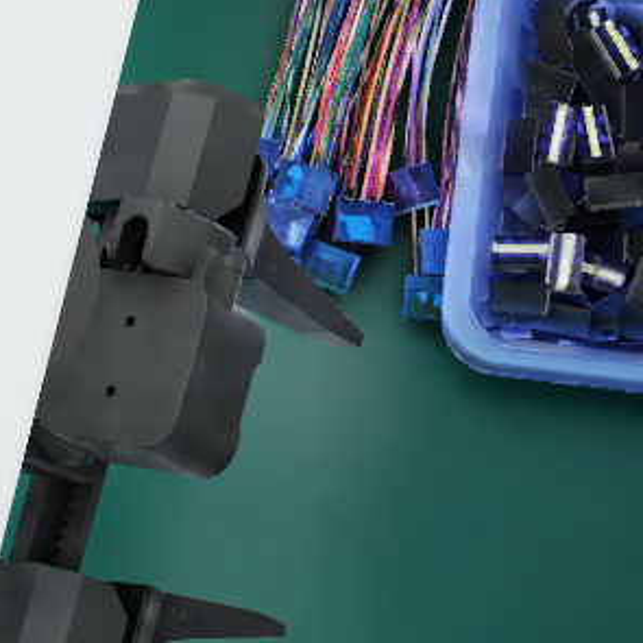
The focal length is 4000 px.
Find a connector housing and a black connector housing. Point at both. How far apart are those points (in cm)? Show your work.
Connector housing: at (596, 125), depth: about 148.8 cm
Black connector housing: at (559, 312), depth: about 146.9 cm
Difference in the image plane: about 7.1 cm
Depth difference = 148.8 - 146.9 = 1.9 cm
Straight-line distance = sqrt(difference in the image plane^2 + depth difference^2) = sqrt(7.1^2 + 1.9^2) = 7.3 cm
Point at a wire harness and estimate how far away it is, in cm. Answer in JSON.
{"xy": [349, 223], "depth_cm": 149.3}
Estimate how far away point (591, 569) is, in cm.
147.1
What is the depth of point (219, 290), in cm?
108.6
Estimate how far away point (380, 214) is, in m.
1.494
